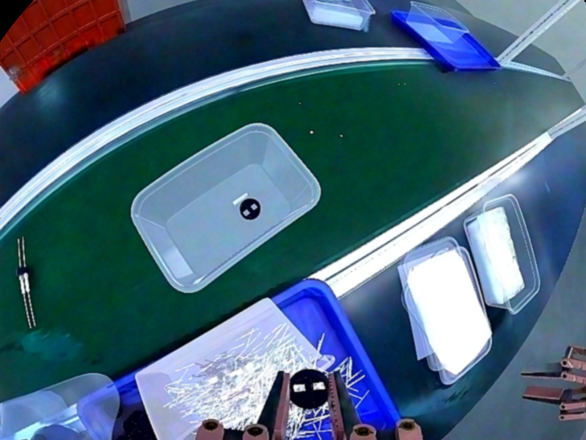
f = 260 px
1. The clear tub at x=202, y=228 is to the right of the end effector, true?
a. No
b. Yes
a. No
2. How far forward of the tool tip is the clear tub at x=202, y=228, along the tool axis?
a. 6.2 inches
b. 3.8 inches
a. 6.2 inches
